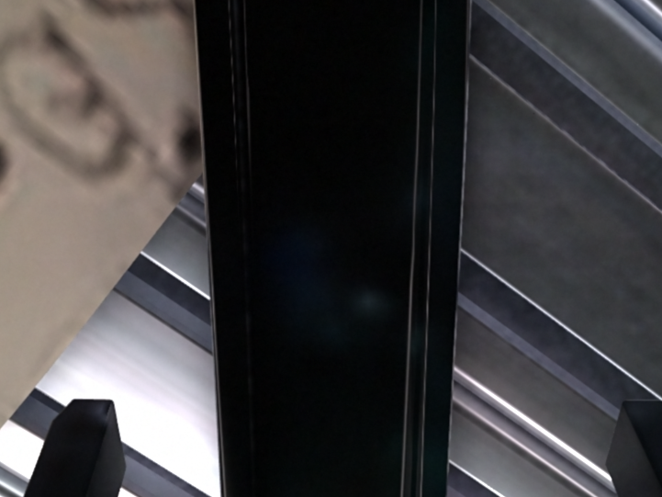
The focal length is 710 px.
What's the distance to pixel (524,178) from the camera position?
Answer: roughly 14.1 centimeters
Compute the depth of pixel (400,43) in camera coordinates.
Answer: roughly 12.3 centimeters
What distance separates pixel (569,458) from the camera?
Answer: roughly 16.1 centimeters
If I'm looking through this camera, how far away is pixel (156,202)?
Answer: roughly 13.4 centimeters
How far back from the lens is pixel (597,154)?
Answer: roughly 14.9 centimeters
Which object, pixel (434,61) or pixel (351,458), has more distance to the camera?
Answer: pixel (351,458)
Straight-line distance, pixel (569,458) to pixel (156,202)?
Answer: roughly 10.7 centimeters
